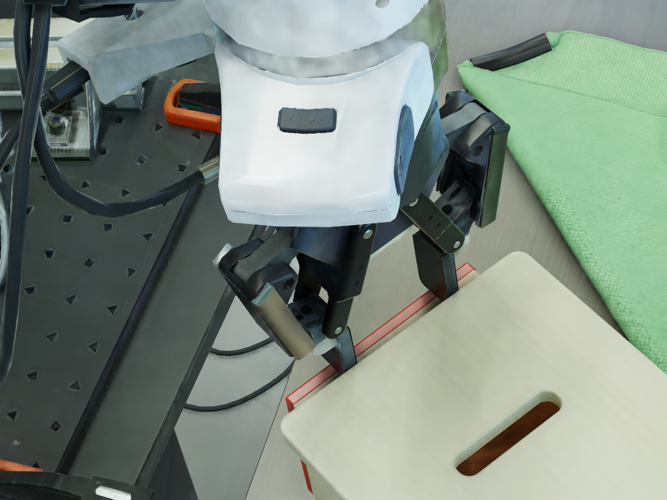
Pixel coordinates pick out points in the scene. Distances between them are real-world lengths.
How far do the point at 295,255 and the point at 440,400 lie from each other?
0.339 ft

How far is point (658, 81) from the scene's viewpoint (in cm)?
100.7

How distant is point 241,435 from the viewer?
5.685 ft

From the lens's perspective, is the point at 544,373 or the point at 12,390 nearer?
the point at 544,373

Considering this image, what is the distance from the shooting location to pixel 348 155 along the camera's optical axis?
0.600 m

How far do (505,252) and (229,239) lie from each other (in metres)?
0.156

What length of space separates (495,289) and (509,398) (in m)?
0.060

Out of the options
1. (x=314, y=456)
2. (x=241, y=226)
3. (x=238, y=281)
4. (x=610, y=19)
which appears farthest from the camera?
(x=610, y=19)

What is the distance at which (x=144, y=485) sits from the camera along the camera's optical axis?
88.6 centimetres

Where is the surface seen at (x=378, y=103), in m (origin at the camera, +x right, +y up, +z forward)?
(0.016, 0.052, 0.606)

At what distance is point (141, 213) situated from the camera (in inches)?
37.95

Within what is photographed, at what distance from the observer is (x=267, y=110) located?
61.2 cm

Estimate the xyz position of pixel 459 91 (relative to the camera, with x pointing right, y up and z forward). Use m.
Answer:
(0.056, 0.071, 0.756)

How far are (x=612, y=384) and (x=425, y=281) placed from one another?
10.7 centimetres

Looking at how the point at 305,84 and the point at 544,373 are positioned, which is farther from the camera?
the point at 544,373

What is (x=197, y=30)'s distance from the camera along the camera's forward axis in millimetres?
685

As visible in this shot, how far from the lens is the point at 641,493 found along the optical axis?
2.374 ft

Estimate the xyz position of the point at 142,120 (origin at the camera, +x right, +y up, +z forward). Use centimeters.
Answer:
(-11.3, 7.7, 100.6)

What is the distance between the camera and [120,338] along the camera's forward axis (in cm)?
91.7

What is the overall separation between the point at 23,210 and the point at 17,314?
0.141 feet

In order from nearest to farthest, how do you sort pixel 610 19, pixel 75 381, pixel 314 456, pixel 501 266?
pixel 314 456, pixel 501 266, pixel 75 381, pixel 610 19

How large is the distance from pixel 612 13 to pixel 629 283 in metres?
0.212
